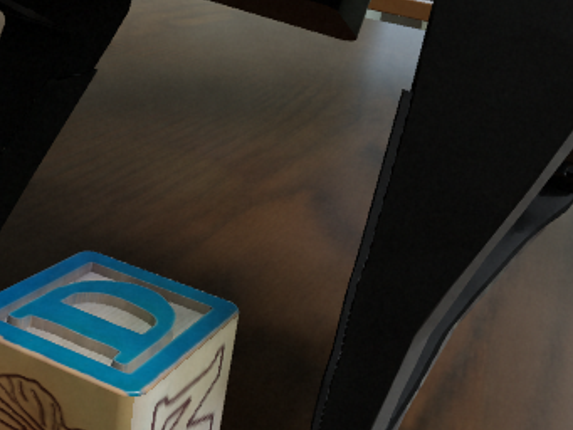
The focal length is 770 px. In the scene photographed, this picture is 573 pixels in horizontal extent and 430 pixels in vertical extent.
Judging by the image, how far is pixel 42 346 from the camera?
10.2 centimetres

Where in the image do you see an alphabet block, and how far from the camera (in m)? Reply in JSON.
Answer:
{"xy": [76, 385], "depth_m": 0.099}

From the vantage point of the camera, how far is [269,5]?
140 mm

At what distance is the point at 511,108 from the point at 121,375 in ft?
0.192

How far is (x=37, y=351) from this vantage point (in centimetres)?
10.1

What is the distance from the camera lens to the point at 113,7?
0.509 feet

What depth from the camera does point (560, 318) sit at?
20.7cm

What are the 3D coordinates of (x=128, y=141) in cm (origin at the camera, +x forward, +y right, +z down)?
(28.4, -5.8, -2.7)

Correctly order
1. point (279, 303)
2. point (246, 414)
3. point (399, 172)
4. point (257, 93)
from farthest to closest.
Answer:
point (257, 93), point (279, 303), point (246, 414), point (399, 172)

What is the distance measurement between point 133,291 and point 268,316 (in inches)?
2.60

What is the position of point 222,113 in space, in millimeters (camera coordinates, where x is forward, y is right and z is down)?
(344, -28, -46)

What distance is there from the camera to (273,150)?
305 mm

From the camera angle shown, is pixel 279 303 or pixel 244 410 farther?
pixel 279 303

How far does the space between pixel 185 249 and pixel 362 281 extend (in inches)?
5.09

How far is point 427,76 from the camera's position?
7.4 centimetres

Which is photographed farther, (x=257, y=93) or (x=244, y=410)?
(x=257, y=93)

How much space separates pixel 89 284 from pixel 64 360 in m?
0.021

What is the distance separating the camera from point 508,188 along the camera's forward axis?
74 millimetres
